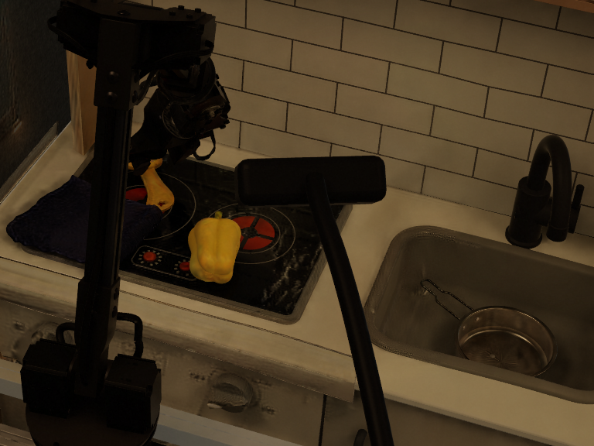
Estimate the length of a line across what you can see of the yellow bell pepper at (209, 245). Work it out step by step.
True span ≈ 4.7 cm
Edge pixels: (188, 243), (238, 249)
Apparent span = √((238 − 188)² + (249 − 243)²) = 50 px
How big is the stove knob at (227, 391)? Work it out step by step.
True span ≈ 3.9 cm
Edge pixels: (210, 388), (252, 396)
Apparent span = √((252 − 210)² + (396 − 388)²) = 43 px
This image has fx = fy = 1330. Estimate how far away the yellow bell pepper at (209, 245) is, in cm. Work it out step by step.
Depth = focal length × true span ÷ apparent span = 1330 × 4.7 ÷ 50 = 125.0 cm
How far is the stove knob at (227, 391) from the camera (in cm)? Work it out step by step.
Depth = focal length × true span ÷ apparent span = 1330 × 3.9 ÷ 43 = 120.6 cm
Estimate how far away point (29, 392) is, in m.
0.970
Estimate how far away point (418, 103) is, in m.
1.301
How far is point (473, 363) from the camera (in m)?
1.182
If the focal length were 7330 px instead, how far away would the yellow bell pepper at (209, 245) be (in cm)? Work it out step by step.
Depth = focal length × true span ÷ apparent span = 7330 × 4.7 ÷ 50 = 689.0 cm
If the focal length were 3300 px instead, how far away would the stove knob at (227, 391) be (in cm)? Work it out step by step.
Depth = focal length × true span ÷ apparent span = 3300 × 3.9 ÷ 43 = 299.3 cm
